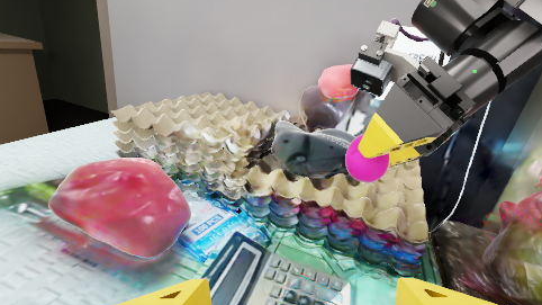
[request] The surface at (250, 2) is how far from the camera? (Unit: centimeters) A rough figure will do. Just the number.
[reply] 64
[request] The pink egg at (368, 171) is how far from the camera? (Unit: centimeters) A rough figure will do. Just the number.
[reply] 24
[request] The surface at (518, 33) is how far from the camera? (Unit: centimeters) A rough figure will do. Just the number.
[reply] 22
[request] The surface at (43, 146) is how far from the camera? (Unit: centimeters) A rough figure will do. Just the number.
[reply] 63
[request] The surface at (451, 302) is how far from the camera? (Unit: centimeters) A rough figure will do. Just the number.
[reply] 6
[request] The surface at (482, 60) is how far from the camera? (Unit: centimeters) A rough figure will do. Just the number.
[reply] 23
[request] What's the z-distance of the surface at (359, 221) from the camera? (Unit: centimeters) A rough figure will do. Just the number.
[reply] 39
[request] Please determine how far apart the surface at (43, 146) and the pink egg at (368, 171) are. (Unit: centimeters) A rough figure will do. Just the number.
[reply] 70
